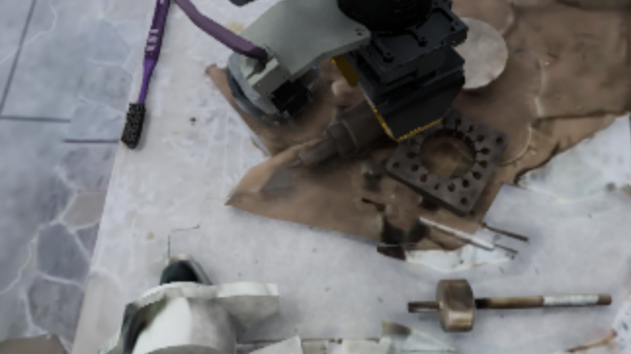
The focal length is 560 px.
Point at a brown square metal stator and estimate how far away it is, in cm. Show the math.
Pixel: (465, 194)
Endpoints: (423, 197), (469, 117)
Apparent size = √((469 - 423)² + (197 - 117)²) = 92 px
Actual size ≈ 7.1 cm
Distance = focal length · actual size / apparent size = 560 · 7.1 / 92 = 43.2 cm
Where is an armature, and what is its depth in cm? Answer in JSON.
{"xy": [352, 126], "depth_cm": 41.6}
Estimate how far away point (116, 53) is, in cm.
108.8
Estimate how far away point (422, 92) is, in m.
0.343
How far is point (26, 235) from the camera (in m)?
0.981
